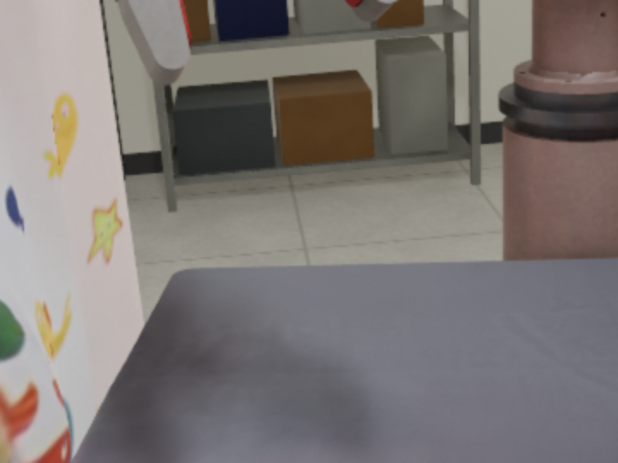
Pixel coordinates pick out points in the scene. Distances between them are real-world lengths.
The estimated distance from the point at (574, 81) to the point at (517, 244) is 17.7 centimetres.
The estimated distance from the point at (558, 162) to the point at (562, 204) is 4.3 centimetres.
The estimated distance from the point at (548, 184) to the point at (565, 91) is 9.1 centimetres.
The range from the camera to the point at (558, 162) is 103.5 centimetres.
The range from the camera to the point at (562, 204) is 104.8 centimetres.
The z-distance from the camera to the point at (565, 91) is 102.0 centimetres.
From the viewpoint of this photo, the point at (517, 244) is 110.1 centimetres away.
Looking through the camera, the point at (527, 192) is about 106.9 centimetres away.
